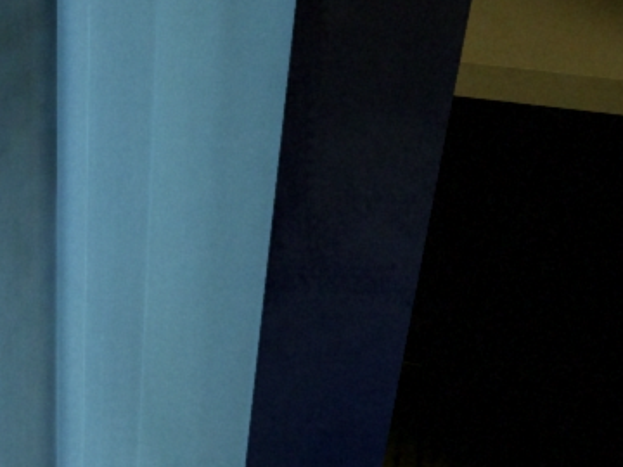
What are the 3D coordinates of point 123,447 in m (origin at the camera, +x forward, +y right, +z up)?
(0.348, -0.046, -0.053)

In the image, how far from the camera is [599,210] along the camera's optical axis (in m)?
1.320

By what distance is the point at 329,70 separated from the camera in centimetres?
15.0

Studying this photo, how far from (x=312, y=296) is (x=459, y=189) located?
1.162 metres

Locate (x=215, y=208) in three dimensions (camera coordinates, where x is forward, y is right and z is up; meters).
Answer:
(0.197, -0.013, 0.003)

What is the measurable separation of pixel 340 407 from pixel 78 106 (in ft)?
0.997

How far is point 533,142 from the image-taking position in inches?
50.68

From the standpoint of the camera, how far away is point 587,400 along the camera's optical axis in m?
1.083

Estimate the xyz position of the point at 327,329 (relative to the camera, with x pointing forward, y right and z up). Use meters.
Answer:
(0.170, 0.002, -0.011)

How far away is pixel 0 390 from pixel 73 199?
13.1 cm

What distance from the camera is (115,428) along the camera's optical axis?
1.217ft

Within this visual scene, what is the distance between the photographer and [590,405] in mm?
1081

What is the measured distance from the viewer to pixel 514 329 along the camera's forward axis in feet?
3.967

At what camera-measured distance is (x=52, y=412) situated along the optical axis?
70.4 centimetres

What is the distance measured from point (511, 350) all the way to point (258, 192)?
1.018m

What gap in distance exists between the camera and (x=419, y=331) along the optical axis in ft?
3.844
